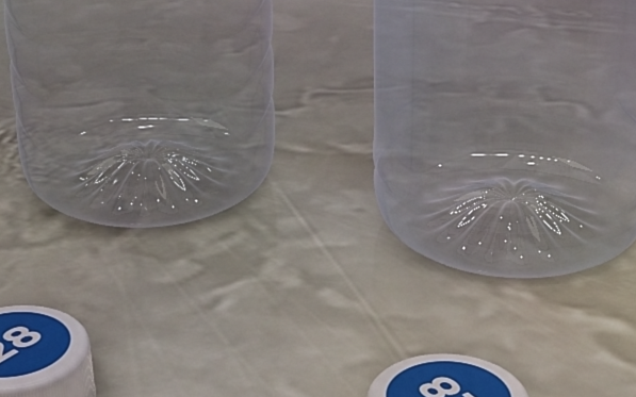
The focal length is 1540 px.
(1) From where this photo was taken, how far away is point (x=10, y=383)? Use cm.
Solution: About 28.5 centimetres.
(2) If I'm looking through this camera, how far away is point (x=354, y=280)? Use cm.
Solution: 34.3 centimetres, roughly.
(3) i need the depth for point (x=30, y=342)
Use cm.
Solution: That's 29.6 centimetres.
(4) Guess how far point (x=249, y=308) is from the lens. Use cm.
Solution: That's 33.3 centimetres.
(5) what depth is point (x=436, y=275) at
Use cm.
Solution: Around 34.5 centimetres.
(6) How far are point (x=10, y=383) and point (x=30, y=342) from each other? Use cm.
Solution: My estimate is 1.3 centimetres.
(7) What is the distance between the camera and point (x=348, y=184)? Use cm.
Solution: About 38.3 centimetres.
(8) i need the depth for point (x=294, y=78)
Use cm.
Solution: Depth: 44.1 centimetres.
